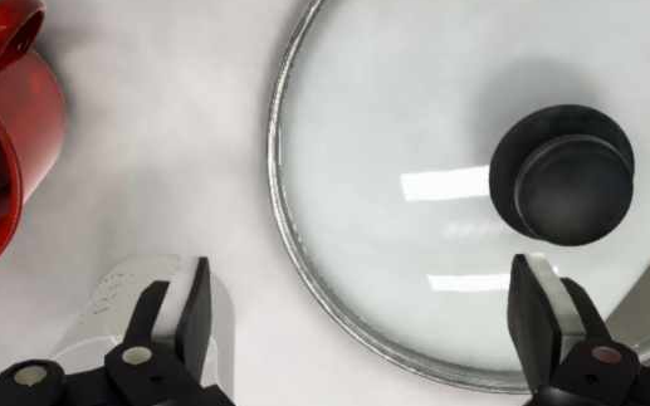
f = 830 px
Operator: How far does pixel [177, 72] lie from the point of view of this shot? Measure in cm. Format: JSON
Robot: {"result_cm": 35.6}
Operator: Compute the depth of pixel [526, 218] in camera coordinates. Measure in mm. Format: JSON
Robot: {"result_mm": 325}
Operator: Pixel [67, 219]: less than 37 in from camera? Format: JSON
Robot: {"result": true}
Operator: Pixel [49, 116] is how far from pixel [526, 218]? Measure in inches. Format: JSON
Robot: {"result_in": 7.7}
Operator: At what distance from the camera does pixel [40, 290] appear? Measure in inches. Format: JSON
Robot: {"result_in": 15.6}
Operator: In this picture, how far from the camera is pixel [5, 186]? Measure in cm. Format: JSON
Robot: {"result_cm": 37.3}
